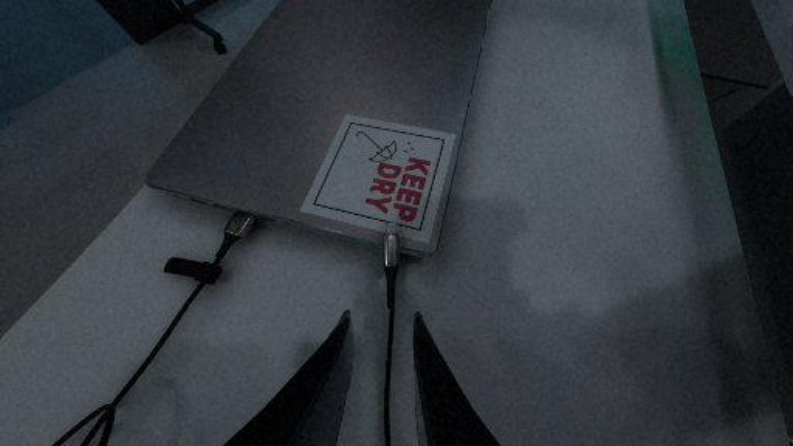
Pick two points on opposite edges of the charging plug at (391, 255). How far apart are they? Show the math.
Real span ≈ 5.1 cm
Edges: (391, 223), (391, 309)
Apparent span = 309 − 223 = 86 px
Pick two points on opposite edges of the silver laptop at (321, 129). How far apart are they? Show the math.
Real span ≈ 23.0 cm
Edges: (181, 129), (464, 129)
Apparent span = 464 − 181 = 283 px
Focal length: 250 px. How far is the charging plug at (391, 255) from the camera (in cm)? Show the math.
Depth = focal length × real span / apparent span = 250 × 5.1 / 86 = 14.8 cm
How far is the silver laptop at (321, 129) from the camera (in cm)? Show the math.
Depth = focal length × real span / apparent span = 250 × 23.0 / 283 = 20.3 cm
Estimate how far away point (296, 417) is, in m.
0.061
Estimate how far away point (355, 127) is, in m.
0.196
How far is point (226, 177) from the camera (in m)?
0.184
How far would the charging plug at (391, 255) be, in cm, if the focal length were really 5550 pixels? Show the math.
Depth = focal length × real span / apparent span = 5550 × 5.1 / 86 = 329.1 cm
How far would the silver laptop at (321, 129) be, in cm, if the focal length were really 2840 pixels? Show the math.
Depth = focal length × real span / apparent span = 2840 × 23.0 / 283 = 230.8 cm
